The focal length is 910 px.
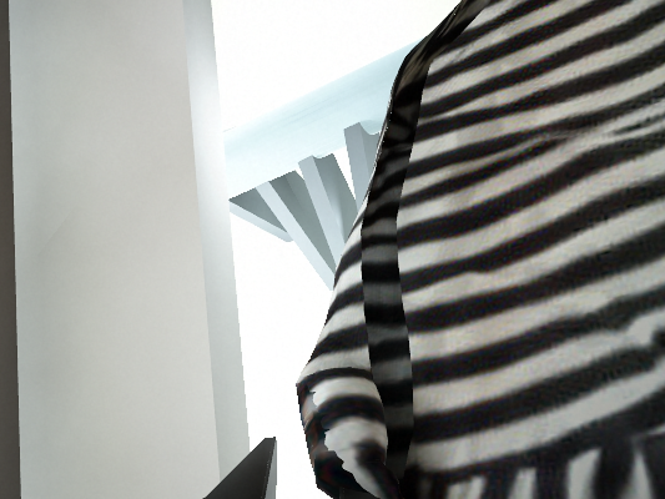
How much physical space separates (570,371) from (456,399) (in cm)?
1.6

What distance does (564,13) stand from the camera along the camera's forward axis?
133 millimetres

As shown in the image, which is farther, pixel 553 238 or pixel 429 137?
pixel 429 137

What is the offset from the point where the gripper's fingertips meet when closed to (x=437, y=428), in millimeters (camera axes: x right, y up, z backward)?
(17, 8, 24)

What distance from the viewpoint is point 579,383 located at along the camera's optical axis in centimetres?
10.4

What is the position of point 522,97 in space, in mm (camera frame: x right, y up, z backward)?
(27, 22, -129)

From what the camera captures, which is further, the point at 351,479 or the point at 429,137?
the point at 429,137

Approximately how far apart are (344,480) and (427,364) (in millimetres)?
19

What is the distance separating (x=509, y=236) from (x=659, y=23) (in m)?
0.035

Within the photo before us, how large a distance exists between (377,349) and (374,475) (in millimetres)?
26

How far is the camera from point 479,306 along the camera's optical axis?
0.117 metres

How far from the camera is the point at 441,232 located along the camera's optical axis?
12.5 centimetres

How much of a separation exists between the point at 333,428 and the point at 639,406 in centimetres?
3.6

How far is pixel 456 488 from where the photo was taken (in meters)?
0.110

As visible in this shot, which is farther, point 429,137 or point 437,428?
point 429,137

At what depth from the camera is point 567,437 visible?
0.103 meters

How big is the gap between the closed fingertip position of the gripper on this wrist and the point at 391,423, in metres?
0.023

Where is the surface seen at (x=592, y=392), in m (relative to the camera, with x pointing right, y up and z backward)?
(0.029, -0.016, -0.103)

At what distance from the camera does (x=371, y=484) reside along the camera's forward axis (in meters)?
0.108

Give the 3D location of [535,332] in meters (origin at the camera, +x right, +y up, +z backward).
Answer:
(0.025, -0.010, -0.110)

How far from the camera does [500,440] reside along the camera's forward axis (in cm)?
10.8

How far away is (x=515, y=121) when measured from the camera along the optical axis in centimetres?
12.7

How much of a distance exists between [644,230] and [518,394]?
0.025m
